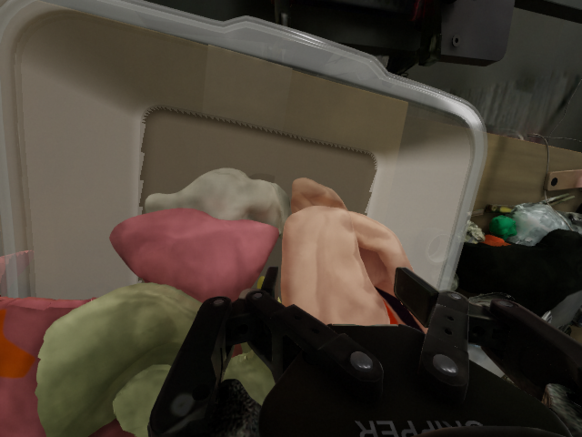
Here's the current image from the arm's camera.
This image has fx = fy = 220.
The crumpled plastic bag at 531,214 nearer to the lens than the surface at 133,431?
no
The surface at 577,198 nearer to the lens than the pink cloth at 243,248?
no
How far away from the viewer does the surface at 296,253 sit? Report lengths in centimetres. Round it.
Estimated at 15 centimetres.
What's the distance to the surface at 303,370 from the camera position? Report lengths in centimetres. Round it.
About 7 centimetres.
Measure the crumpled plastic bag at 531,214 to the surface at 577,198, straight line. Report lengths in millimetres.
My estimate is 290 millimetres.
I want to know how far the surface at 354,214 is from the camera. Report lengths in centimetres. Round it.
Estimated at 16 centimetres.
